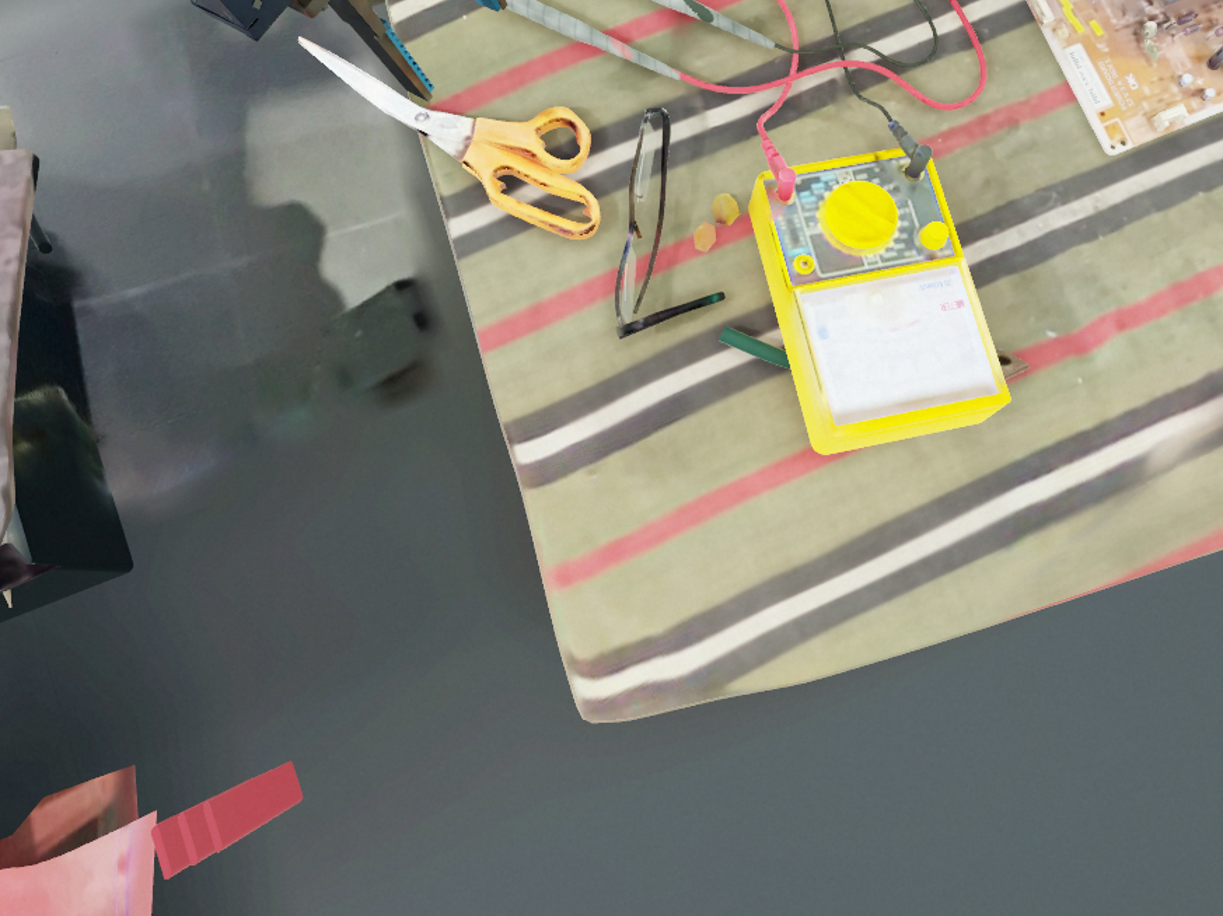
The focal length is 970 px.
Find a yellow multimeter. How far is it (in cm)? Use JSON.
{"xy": [891, 339], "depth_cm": 50.5}
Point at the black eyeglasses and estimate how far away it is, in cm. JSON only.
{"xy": [645, 168], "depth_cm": 56.0}
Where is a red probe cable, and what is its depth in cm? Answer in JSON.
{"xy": [958, 10], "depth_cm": 59.2}
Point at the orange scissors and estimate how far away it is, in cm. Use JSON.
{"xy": [471, 139], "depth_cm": 56.8}
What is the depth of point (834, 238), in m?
0.524
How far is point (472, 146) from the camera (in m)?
0.564
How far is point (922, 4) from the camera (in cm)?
59.4
